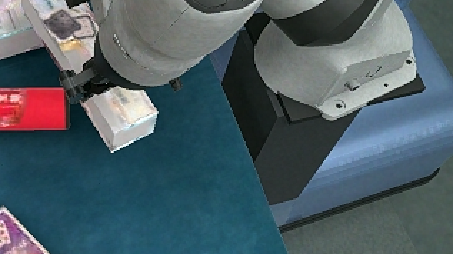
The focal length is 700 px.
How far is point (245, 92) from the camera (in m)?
0.982
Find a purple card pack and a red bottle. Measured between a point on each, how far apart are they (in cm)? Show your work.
Purple card pack: pixel (12, 240), depth ≈ 76.6 cm
Red bottle: pixel (20, 113), depth ≈ 80.1 cm
Difference in the image plane ≈ 14.5 cm
Depth difference = 80.1 - 76.6 = 3.5 cm
Total distance = sqrt(difference in the image plane^2 + depth difference^2) = sqrt(14.5^2 + 3.5^2) = 14.9 cm
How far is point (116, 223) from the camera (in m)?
0.810
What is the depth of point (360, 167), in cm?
132.1
